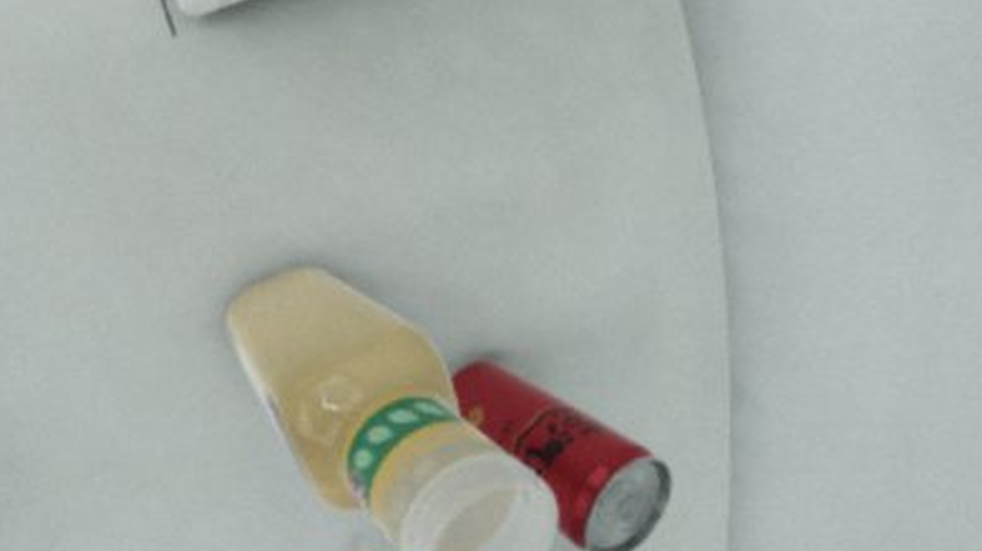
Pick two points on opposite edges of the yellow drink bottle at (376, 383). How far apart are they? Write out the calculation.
Real span ≈ 6.0 cm
Edge pixels: (287, 447), (432, 344)
Span in the image = √((432 - 287)² + (447 - 344)²) = 178 px
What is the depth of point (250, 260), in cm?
29.9
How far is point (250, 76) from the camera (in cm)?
27.2
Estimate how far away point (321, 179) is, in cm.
30.3
